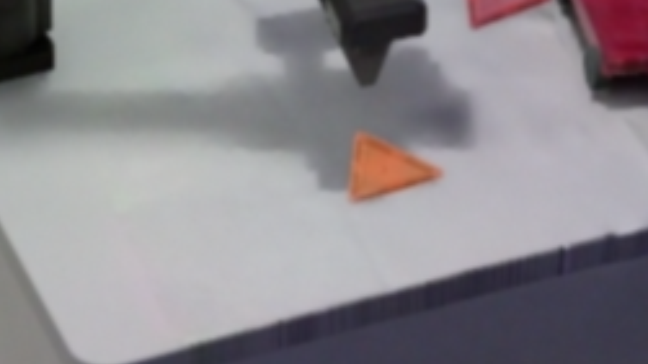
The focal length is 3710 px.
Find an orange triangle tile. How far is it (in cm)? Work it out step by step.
Location: (373, 171)
Opposite edges: (351, 167), (443, 177)
Span in the image = sqrt((443 - 351)**2 + (177 - 167)**2) = 93 px
Physical span ~ 6.4 cm
Distance from the camera = focal length * physical span / span in the image = 3710 * 6.4 / 93 = 255.3 cm
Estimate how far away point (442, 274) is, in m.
2.49
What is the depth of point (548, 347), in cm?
257.4
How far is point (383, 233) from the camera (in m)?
2.52
